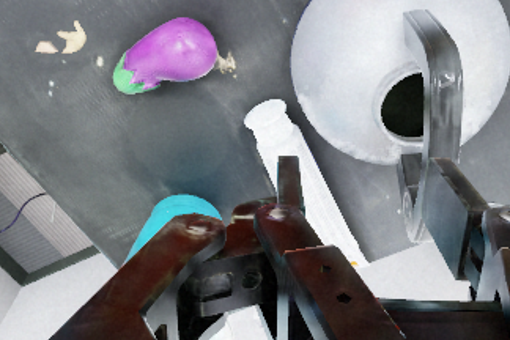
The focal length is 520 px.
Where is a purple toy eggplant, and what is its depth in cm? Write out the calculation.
Position in the image: (137, 70)
Edge pixels: (118, 65), (215, 41)
Size in pixels = sqrt((215 - 118)^2 + (65 - 41)^2) = 100 px
Actual size ≈ 6.8 cm
Distance = focal length * actual size / size in pixels = 520 * 6.8 / 100 = 35.4 cm
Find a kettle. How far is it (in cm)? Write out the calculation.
Position in the image: (391, 77)
Edge pixels: (333, 144), (499, 3)
Size in pixels = sqrt((499 - 333)^2 + (144 - 3)^2) = 218 px
Actual size ≈ 12.4 cm
Distance = focal length * actual size / size in pixels = 520 * 12.4 / 218 = 29.6 cm
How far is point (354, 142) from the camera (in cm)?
31.8
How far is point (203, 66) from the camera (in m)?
0.338
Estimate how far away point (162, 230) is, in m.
0.116
